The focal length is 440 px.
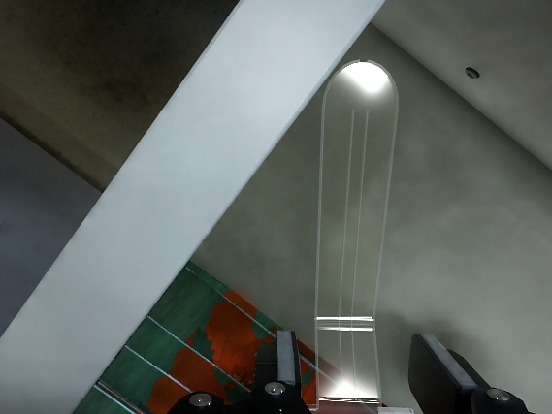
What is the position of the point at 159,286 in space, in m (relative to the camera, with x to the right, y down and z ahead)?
(-0.018, 0.012, 0.068)

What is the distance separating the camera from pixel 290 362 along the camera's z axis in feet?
0.43

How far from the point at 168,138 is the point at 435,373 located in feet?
0.37

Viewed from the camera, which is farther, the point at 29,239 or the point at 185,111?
the point at 29,239

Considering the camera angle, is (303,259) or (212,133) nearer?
(212,133)

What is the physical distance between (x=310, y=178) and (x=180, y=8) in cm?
82.3

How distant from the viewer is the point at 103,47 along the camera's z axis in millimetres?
881

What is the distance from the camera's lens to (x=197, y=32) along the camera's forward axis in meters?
0.88

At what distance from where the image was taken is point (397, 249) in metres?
0.18

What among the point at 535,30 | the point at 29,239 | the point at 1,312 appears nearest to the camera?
the point at 535,30

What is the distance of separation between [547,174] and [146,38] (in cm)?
85.8

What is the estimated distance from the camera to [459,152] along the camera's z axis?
0.17 m

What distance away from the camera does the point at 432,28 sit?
0.14 m

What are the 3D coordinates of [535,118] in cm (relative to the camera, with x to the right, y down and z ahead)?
(8.2, -2.8, 14.3)

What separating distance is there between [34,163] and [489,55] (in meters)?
0.75

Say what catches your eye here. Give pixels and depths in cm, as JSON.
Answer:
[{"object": "clear plastic cake server", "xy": [358, 209], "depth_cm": 16.7}]

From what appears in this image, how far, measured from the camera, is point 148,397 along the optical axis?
181 mm

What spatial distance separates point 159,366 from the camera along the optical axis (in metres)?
0.18
